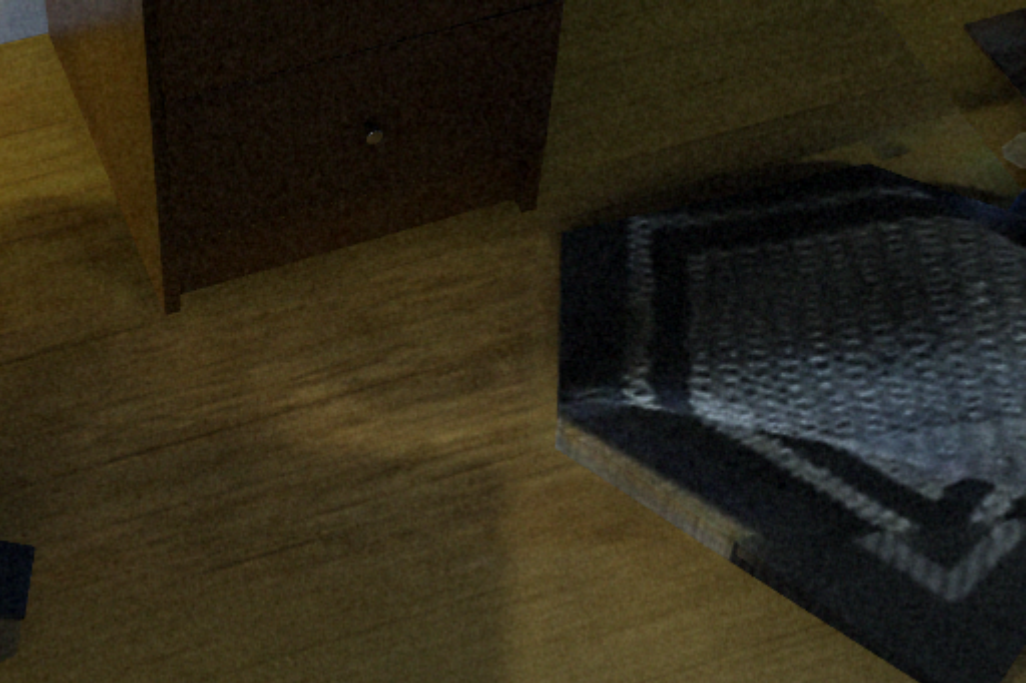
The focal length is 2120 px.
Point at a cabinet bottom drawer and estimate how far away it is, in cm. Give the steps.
Location: (401, 137)
Opposite edges: (166, 171), (554, 74)
Size in the image = √((554 − 166)² + (171 − 74)²) = 400 px
Actual size ≈ 35.3 cm
Depth = focal length × actual size ÷ size in the image = 2120 × 35.3 ÷ 400 = 187.1 cm
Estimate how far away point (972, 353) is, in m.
1.80
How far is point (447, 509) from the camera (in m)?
1.79
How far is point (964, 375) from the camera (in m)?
1.79
